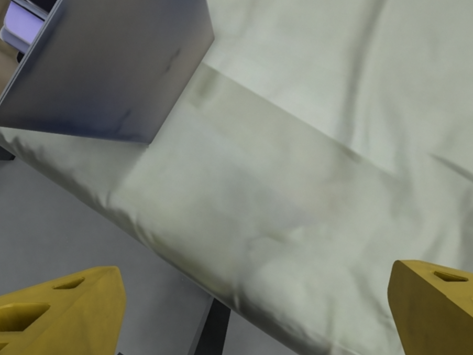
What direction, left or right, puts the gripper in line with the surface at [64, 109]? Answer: For the surface at [64, 109], it's left.
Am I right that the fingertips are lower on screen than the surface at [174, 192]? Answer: Yes.
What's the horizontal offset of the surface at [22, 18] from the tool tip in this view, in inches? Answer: 8.9 in left or so.
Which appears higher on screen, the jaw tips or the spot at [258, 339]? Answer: In the 2D image, the jaw tips appear higher than the spot at [258, 339].
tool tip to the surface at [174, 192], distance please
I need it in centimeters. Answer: The gap is 29.1 cm.
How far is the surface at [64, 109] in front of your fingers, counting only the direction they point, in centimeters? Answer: About 11.7 cm.
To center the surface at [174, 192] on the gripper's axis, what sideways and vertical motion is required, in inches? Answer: Go 2.9 in left and 5.1 in down.
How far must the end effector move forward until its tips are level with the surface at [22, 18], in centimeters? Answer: Approx. 31.6 cm.
